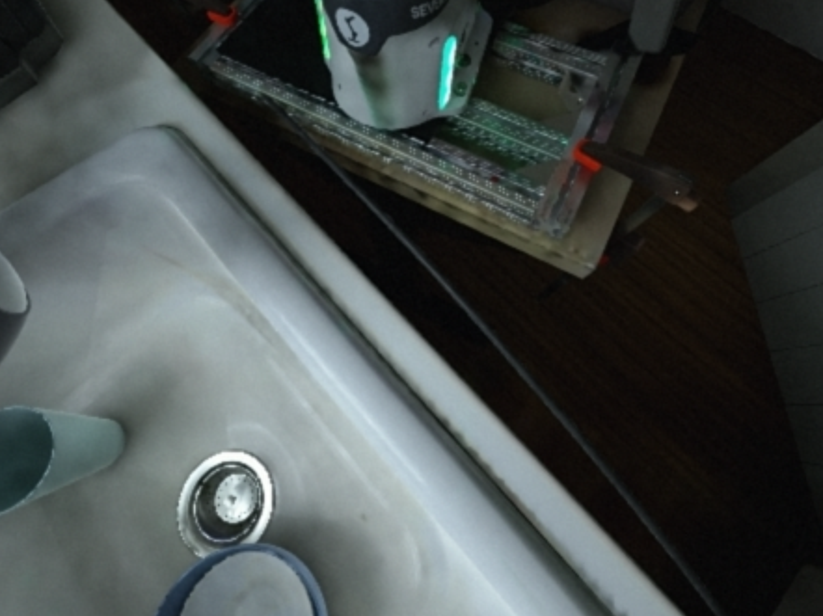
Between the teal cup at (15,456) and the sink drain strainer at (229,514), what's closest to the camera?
The teal cup.

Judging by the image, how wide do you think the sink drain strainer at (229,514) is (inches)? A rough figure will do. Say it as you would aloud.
Three inches.

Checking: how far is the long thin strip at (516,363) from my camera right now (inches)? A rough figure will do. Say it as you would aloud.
Nine inches.

